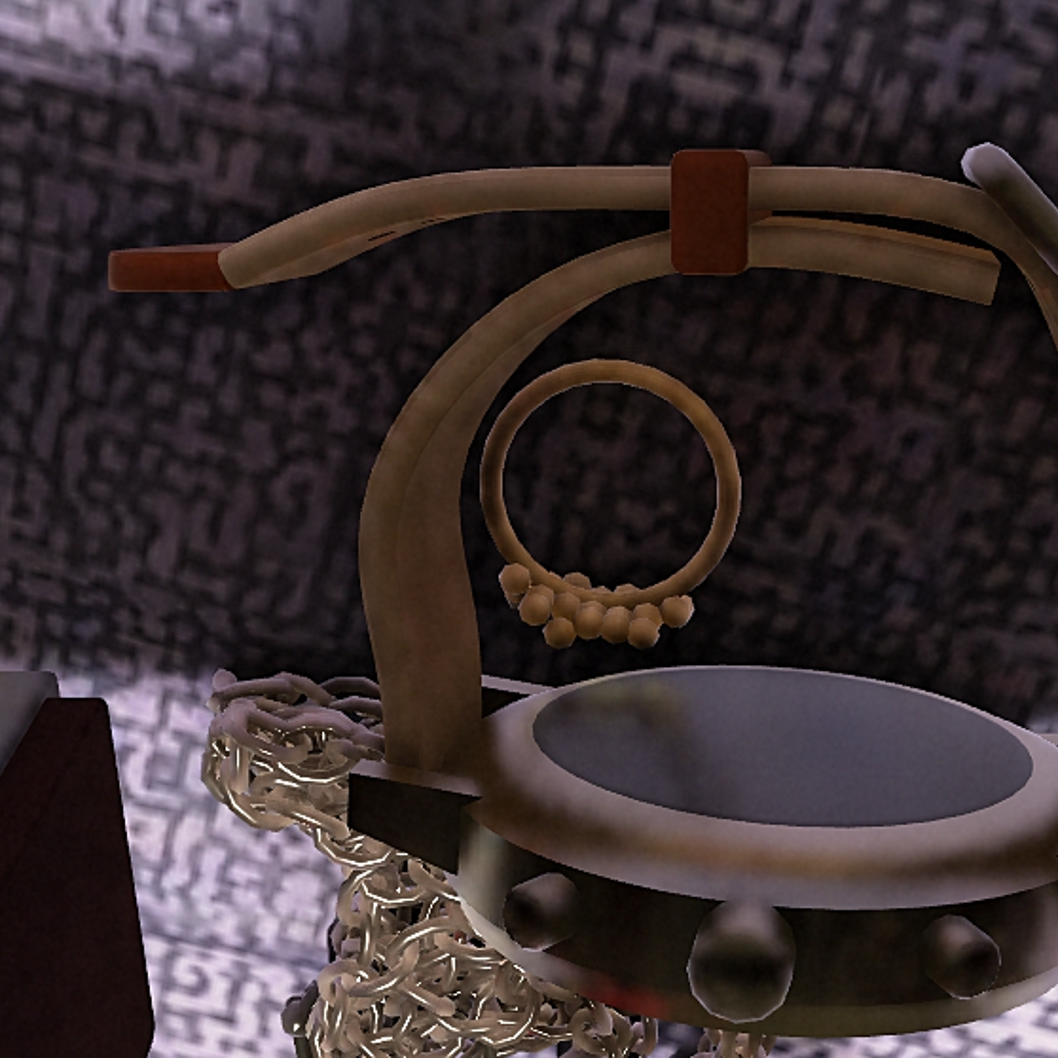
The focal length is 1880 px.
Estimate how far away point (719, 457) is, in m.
0.13
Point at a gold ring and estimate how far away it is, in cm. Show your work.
Position in the image: (605, 605)
Edge pixels: (606, 640), (613, 360)
Span in the image = √((613 - 606)² + (640 - 360)²) = 280 px
Real span ≈ 2.0 cm
Distance = focal length × real span / span in the image = 1880 × 2.0 / 280 = 13.4 cm
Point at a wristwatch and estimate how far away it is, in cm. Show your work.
Position in the image: (581, 844)
Edge pixels: (597, 166), (782, 1036)
Span in the image = √((782 - 597)² + (1036 - 166)²) = 889 px
Real span ≈ 5.1 cm
Distance = focal length × real span / span in the image = 1880 × 5.1 / 889 = 10.8 cm
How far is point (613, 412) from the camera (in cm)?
13.8
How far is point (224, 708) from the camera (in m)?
0.14
